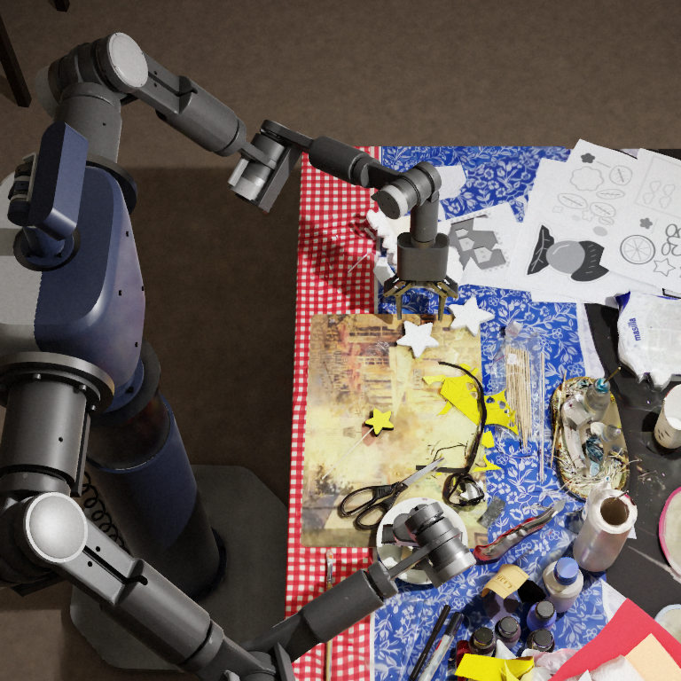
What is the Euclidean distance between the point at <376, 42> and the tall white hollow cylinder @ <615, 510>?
6.8 ft
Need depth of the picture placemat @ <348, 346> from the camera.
7.4 ft
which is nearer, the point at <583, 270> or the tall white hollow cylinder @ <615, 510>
the tall white hollow cylinder @ <615, 510>
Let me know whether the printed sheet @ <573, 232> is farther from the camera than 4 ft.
yes
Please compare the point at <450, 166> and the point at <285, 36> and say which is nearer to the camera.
the point at <450, 166>
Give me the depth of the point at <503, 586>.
6.3 ft
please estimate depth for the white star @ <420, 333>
7.4 ft
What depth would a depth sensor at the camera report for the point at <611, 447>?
7.0 ft
